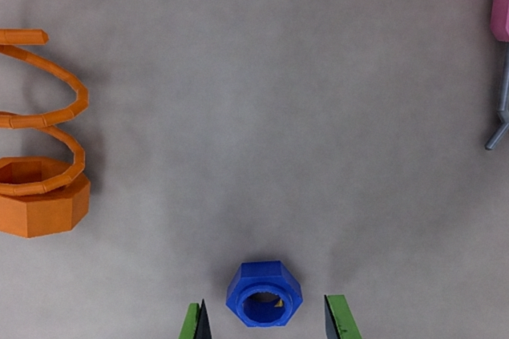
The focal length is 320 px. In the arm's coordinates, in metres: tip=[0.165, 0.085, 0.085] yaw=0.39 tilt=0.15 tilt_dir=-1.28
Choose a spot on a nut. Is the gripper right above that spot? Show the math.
Nut: pixel (248, 275)
Going straight down, the gripper lands at: (264, 284)
Error right in the image ≈ -0.007 m
Error up in the image ≈ 0.016 m
Image right, in the arm's axes = (cos(yaw), sin(yaw)) = (cos(0.39), sin(0.39)) = (0.925, 0.380)
Image up, in the arm's axes = (-sin(yaw), cos(yaw)) = (-0.380, 0.925)
Move = error right * image right + error up * image up = -0.007 * (0.925, 0.380) + 0.016 * (-0.380, 0.925) = (-0.013, 0.012) m
Goal = tip + move = (0.165, 0.085) + (-0.013, 0.012) = (0.152, 0.097) m
Distance to move = sqrt((-0.013)^2 + 0.012^2) = 0.018 m
Lined up (within 0.02 m)? 0.018 < 0.02, so yes
